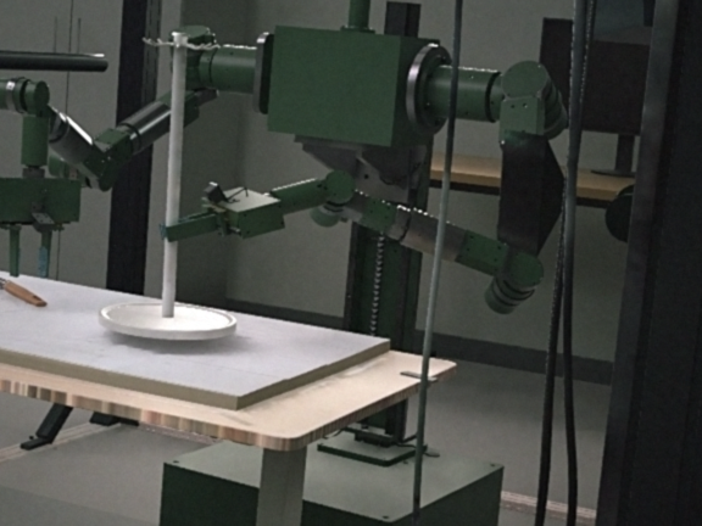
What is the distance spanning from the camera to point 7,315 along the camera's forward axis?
92.63 inches

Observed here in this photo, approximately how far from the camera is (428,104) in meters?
2.758

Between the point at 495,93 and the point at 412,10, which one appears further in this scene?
the point at 412,10

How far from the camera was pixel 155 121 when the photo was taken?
2.912 metres

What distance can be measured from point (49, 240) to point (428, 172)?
92.7cm

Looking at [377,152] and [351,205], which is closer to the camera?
[351,205]

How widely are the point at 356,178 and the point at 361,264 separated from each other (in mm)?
190

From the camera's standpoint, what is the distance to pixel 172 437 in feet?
13.326

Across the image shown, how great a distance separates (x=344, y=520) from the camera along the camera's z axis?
276.4cm

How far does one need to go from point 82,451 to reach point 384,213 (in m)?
1.735

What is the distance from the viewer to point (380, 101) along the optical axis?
2762 millimetres

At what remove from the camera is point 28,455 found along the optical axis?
3783 mm

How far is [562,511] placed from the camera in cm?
361.3

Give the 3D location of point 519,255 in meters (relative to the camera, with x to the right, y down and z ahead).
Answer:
(0.271, -0.013, 2.438)

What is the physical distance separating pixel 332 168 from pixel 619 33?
1.660m

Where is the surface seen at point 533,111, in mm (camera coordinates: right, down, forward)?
(309, -258, 2582)

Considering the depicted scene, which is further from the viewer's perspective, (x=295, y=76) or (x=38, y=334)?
(x=295, y=76)
